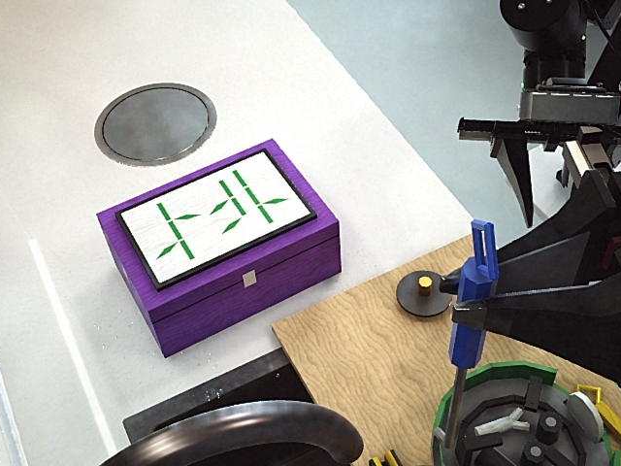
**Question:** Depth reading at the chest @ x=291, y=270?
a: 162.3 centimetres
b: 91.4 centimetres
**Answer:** b

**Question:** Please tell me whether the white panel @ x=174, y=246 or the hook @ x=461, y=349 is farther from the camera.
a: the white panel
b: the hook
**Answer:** a

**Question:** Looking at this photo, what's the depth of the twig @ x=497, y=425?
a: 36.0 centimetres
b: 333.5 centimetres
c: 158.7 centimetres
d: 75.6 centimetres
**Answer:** d

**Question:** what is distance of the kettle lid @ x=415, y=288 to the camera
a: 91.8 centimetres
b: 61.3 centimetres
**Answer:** a

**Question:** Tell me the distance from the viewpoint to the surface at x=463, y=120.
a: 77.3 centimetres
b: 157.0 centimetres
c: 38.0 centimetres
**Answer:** a

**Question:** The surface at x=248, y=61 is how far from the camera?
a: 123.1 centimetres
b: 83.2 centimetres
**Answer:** a

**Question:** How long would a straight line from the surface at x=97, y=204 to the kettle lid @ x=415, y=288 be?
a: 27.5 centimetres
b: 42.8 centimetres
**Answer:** b

